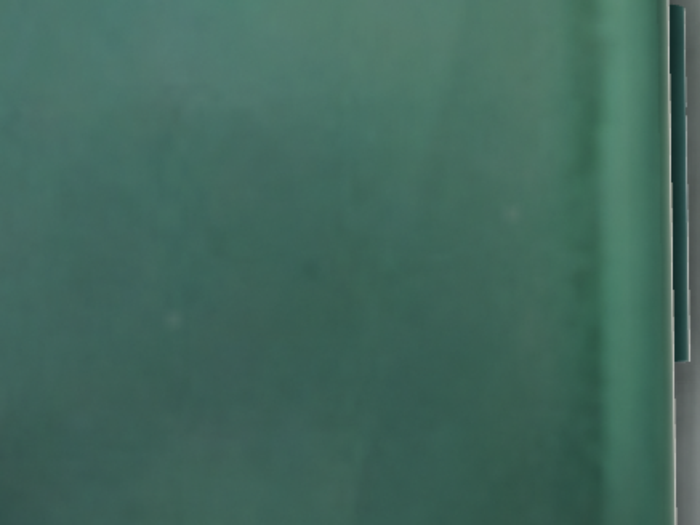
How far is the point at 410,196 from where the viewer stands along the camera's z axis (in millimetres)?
98

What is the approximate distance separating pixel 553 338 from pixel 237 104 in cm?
2.4

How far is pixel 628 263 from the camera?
0.096m

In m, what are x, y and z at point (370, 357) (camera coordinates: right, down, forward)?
(0.001, 0.006, 0.098)

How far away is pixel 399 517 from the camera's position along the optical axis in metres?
0.097

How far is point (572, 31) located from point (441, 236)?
0.015 meters

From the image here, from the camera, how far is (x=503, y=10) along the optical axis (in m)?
0.098

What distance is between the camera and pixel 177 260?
0.327ft

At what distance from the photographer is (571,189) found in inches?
3.82

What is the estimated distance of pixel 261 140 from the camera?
0.327ft

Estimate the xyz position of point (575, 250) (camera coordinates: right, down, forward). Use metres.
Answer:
(0.014, -0.001, 0.097)

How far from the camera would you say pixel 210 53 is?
3.96 inches

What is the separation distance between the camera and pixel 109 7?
0.102 m

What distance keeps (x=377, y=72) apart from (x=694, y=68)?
0.035m

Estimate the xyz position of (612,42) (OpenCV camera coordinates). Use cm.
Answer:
(1.6, -1.3, 9.7)
